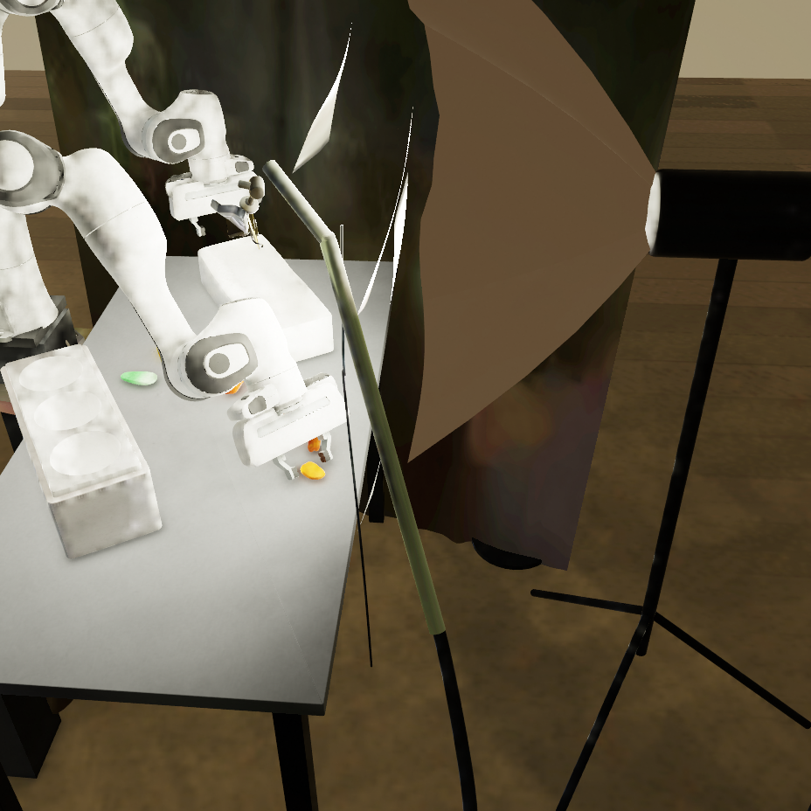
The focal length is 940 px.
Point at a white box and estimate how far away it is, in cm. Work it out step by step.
Pixel: (102, 498)
Edges: (32, 464), (129, 429)
Span in pixels = √((129 − 32)² + (464 − 429)²) = 103 px
True span ≈ 15.0 cm
Distance = focal length × true span ÷ span in pixels = 940 × 15.0 ÷ 103 = 136.9 cm
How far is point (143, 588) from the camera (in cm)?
136.5
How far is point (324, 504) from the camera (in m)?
1.50
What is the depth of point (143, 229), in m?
1.39
